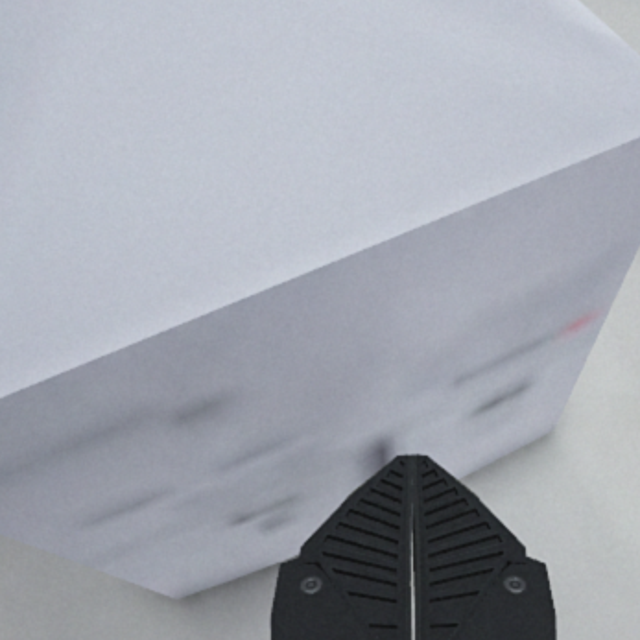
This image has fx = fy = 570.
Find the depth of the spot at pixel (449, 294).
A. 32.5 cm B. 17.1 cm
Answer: B. 17.1 cm
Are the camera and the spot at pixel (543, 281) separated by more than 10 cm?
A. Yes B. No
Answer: A. Yes
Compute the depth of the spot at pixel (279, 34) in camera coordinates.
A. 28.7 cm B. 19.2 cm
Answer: B. 19.2 cm
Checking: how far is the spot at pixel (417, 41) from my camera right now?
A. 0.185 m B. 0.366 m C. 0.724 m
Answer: A. 0.185 m
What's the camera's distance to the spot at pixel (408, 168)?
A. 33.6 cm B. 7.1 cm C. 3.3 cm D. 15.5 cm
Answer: D. 15.5 cm
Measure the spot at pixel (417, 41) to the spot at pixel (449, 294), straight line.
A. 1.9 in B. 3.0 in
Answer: B. 3.0 in
